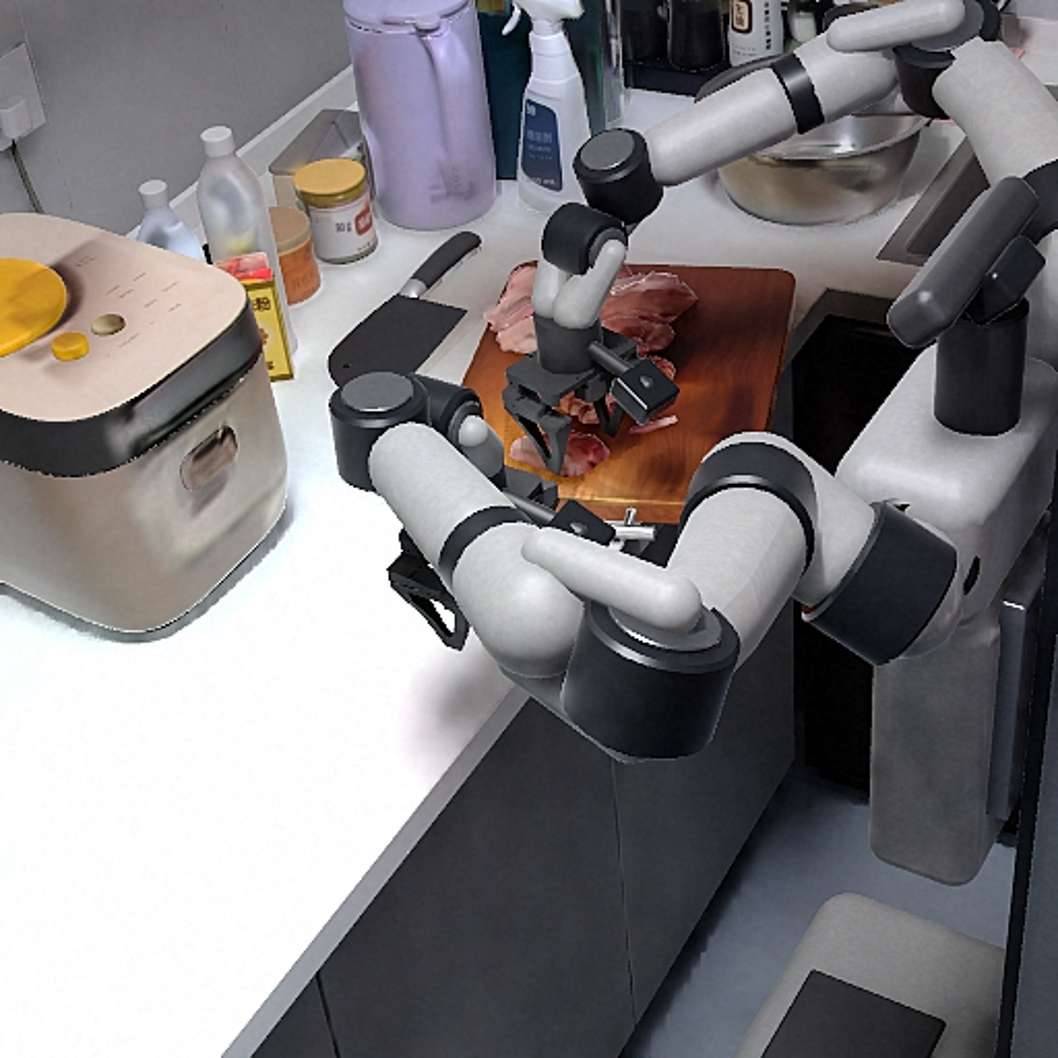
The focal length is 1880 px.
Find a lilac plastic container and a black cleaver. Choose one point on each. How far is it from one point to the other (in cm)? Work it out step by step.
Lilac plastic container: at (414, 96), depth ≈ 197.7 cm
Black cleaver: at (416, 339), depth ≈ 190.3 cm
Gap across the image ≈ 26.5 cm
Depth gap = 197.7 - 190.3 = 7.4 cm
Distance = sqrt(gap across the image^2 + depth gap^2) = sqrt(26.5^2 + 7.4^2) = 27.5 cm
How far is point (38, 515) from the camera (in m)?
1.492
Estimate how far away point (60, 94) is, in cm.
191.9
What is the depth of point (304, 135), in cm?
216.1
